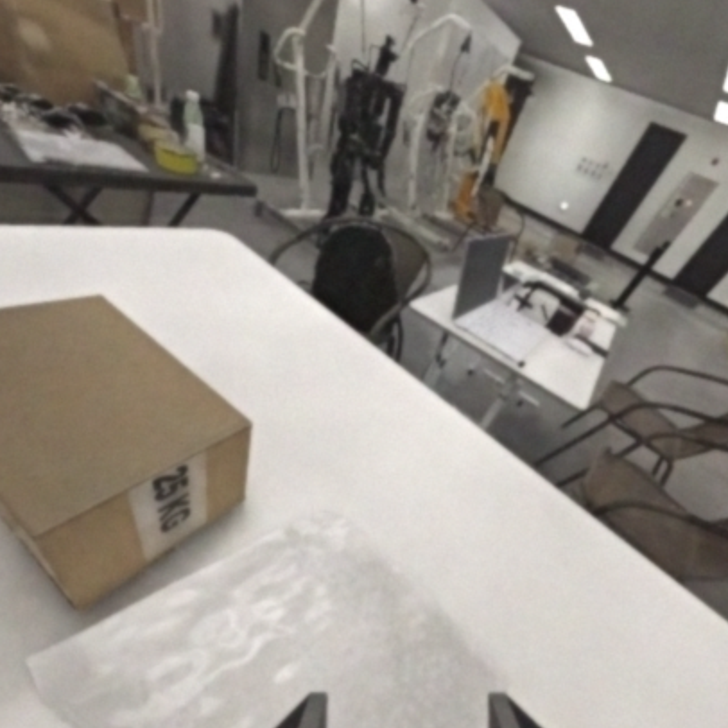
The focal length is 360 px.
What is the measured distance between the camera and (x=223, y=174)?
144.8cm

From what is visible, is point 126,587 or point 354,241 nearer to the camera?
point 126,587

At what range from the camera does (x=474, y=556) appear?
0.366 m

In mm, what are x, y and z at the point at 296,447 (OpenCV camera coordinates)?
(-76, 107, 434)

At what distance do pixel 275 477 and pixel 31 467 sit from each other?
7.99 inches

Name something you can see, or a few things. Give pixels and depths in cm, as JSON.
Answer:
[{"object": "brown cardboard box", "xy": [137, 481], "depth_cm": 23.4}, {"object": "laptop", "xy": [481, 312], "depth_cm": 121.6}]

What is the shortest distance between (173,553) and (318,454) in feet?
0.576

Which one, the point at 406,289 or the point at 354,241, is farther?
the point at 406,289

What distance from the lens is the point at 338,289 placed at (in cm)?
141.0

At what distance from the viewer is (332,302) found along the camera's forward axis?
143.8 centimetres

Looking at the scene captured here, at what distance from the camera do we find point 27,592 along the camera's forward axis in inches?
10.29

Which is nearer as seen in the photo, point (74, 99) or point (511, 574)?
point (511, 574)

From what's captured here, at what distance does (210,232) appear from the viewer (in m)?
0.873

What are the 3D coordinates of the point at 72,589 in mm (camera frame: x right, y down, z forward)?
(-187, 150, 235)

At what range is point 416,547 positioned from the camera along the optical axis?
0.359 meters

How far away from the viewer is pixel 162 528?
0.275 meters

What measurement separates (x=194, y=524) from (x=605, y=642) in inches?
16.75

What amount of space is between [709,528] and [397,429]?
2.886 ft
